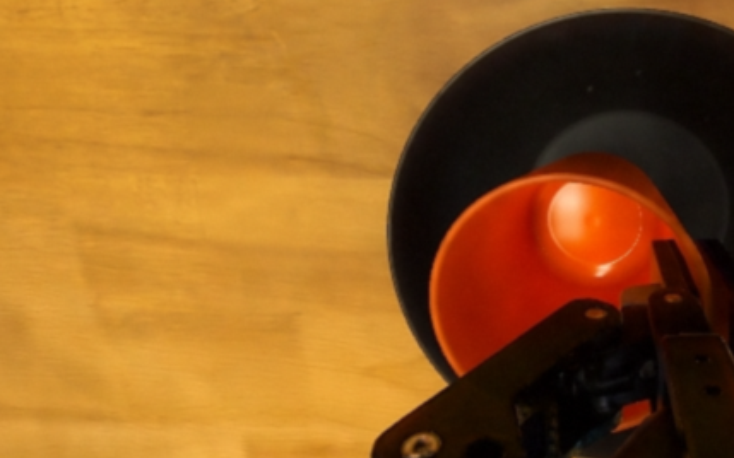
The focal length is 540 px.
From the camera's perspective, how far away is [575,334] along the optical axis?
102 millimetres

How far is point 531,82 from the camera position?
20.4 centimetres

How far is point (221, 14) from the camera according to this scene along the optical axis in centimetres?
29.2

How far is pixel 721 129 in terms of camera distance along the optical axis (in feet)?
0.60

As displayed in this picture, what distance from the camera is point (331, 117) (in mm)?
283

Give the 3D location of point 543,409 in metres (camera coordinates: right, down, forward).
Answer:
(0.034, 0.033, 0.096)

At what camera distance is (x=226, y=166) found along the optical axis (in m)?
0.32

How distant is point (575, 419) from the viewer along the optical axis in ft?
0.37

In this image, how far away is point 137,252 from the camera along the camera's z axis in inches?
14.50

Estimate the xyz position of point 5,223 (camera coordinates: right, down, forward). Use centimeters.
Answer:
(-18.0, -0.9, 40.4)

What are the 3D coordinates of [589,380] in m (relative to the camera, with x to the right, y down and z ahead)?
(0.049, 0.033, 0.110)

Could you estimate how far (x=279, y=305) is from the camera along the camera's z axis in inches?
13.26
